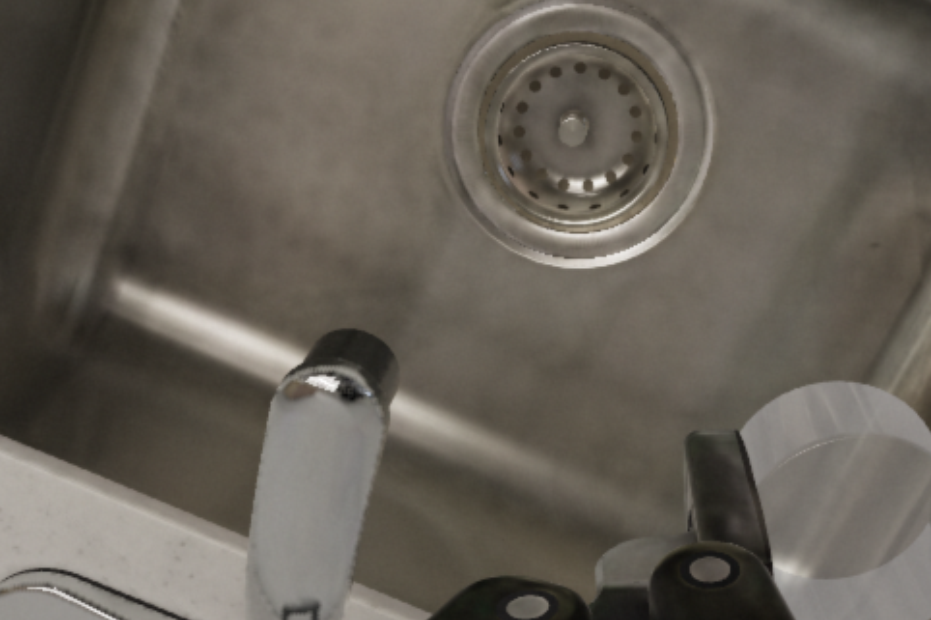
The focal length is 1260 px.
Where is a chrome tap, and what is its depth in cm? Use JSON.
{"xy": [327, 481], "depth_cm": 26.9}
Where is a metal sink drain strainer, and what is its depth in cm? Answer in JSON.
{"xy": [570, 116], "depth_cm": 55.0}
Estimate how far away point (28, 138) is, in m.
0.490
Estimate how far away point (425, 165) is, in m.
0.546
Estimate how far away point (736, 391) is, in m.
0.573
